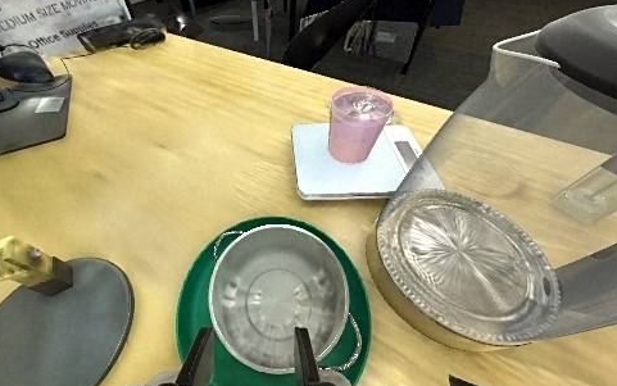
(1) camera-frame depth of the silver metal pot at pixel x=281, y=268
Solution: 27.4 cm
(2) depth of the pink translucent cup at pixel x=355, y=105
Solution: 34.5 cm
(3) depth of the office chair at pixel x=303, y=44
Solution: 76.8 cm
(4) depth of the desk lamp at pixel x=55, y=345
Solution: 19.5 cm
